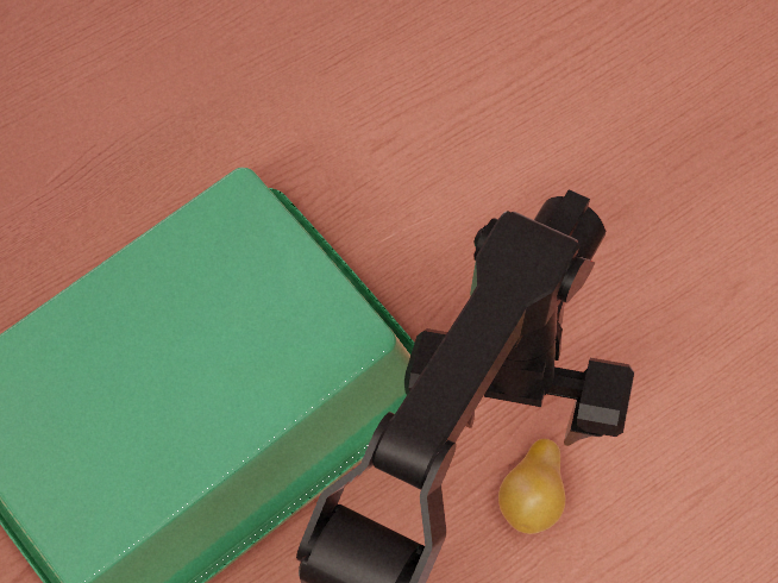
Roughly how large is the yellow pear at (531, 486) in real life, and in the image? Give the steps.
Real span ~ 8.9 cm
Edges: (531, 444), (531, 534)
Apparent span = 534 - 444 = 90 px
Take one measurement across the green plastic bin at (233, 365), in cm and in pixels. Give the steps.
Real span ~ 41.7 cm
Edges: (5, 531), (353, 270)
Apparent span = sqrt((353 - 5)**2 + (531 - 270)**2) = 435 px
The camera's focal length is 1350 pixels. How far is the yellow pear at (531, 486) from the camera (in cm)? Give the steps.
Distance from the camera = focal length * real span / apparent span = 1350 * 8.9 / 90 = 133.5 cm
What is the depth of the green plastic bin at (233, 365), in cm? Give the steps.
Distance from the camera = focal length * real span / apparent span = 1350 * 41.7 / 435 = 129.4 cm
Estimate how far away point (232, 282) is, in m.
1.23
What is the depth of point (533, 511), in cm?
123.4
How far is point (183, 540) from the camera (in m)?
1.20
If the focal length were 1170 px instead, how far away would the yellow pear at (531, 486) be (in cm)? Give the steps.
Distance from the camera = focal length * real span / apparent span = 1170 * 8.9 / 90 = 115.7 cm
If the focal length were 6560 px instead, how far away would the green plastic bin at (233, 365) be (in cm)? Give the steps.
Distance from the camera = focal length * real span / apparent span = 6560 * 41.7 / 435 = 628.9 cm
